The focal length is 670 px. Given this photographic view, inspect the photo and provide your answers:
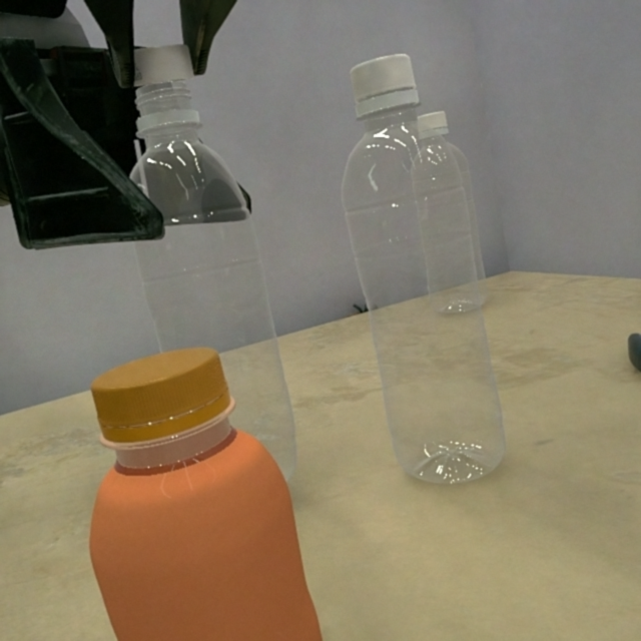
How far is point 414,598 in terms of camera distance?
0.257 meters

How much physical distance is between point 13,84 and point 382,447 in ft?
0.909

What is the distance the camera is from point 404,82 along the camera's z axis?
0.313 metres

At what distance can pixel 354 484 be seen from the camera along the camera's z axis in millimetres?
365

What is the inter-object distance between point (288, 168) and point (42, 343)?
35.1cm

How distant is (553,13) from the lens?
74.4 cm

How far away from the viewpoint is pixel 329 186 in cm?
84.2

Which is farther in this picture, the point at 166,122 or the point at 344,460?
the point at 344,460

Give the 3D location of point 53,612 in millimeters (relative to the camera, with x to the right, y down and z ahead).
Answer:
(-120, 131, 302)

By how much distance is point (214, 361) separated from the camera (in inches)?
7.93

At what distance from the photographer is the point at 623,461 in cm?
32.7

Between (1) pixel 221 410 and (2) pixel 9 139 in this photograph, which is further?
(2) pixel 9 139

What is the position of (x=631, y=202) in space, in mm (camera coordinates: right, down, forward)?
(329, -124, 710)

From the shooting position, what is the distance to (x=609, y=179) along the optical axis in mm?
731

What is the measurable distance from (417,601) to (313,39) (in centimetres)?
71.9

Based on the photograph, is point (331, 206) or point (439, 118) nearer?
point (439, 118)

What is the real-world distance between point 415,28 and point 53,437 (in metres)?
0.652
